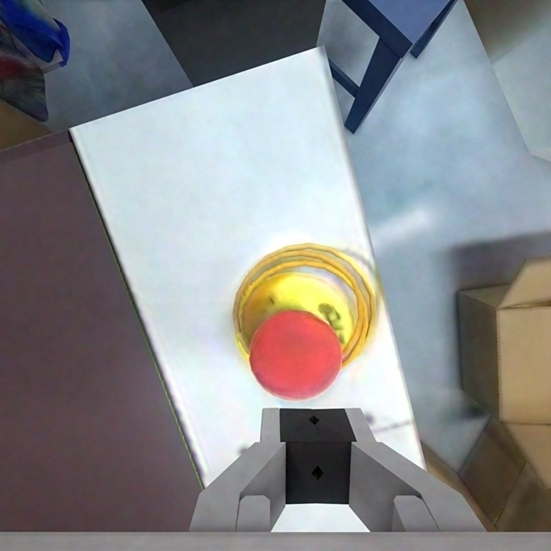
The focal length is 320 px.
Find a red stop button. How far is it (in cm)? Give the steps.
Position in the image: (288, 342)
Edge pixels: (249, 350), (342, 360)
Size in pixels = sqrt((342 - 249)^2 + (360 - 350)^2) = 94 px
Real size ≈ 4.2 cm
Distance = focal length * real size / size in pixels = 320 * 4.2 / 94 = 14.3 cm
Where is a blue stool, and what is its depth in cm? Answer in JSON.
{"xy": [407, 32], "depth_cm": 55.2}
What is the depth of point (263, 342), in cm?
14.3
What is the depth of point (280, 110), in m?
0.159
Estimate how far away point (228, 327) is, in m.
0.179
